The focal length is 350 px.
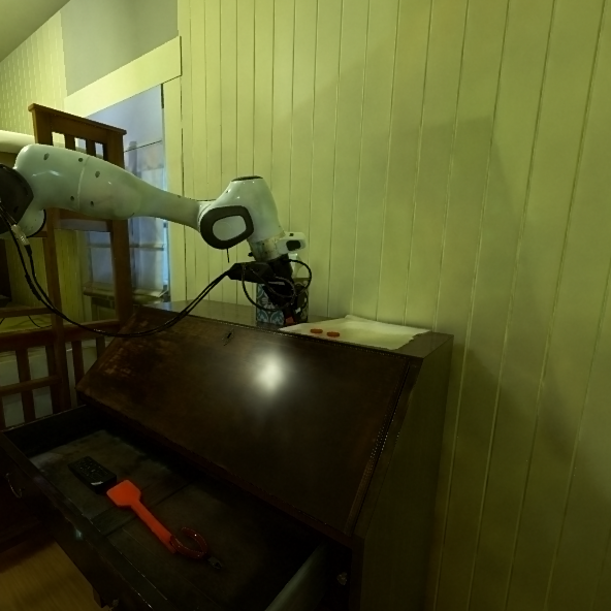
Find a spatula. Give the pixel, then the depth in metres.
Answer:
(131, 497), 0.760 metres

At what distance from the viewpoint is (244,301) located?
53.66 inches

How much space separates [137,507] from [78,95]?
2126 mm

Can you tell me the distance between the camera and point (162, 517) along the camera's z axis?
0.731 m

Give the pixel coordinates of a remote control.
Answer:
(79, 470)

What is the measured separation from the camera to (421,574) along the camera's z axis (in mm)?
952

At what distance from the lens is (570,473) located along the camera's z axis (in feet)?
2.703

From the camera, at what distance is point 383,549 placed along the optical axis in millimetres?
631

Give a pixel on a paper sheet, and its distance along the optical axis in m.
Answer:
(387,339), 0.841 m

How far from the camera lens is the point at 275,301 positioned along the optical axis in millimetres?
907

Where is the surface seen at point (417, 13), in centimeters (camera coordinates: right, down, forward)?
(27.9, -72.9, 92.8)

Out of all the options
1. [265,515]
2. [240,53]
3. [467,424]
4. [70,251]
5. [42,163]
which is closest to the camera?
[42,163]

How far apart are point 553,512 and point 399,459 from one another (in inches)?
20.22

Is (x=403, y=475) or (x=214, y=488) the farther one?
(x=214, y=488)

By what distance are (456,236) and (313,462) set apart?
65.8 cm

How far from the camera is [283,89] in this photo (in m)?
1.172

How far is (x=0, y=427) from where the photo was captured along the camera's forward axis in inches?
52.12

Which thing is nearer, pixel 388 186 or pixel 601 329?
pixel 601 329

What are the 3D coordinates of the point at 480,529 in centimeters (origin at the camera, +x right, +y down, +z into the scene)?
(47.5, 61.5, 94.5)

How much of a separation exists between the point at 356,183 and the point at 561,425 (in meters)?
0.815
